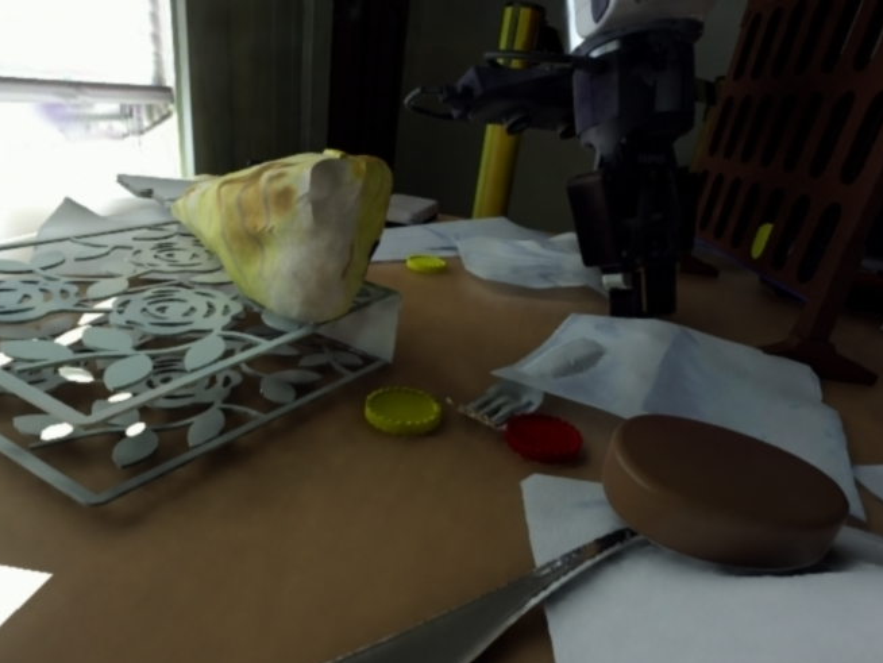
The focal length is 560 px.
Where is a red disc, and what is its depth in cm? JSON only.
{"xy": [523, 432], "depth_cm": 24.1}
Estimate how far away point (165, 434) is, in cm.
21.2
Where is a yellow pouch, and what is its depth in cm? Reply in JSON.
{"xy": [307, 227], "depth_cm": 19.2}
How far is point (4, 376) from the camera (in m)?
0.164
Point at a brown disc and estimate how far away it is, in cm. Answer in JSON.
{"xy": [750, 478], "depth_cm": 16.6}
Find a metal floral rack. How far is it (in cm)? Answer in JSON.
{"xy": [373, 320], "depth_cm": 28.4}
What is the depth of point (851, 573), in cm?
13.8
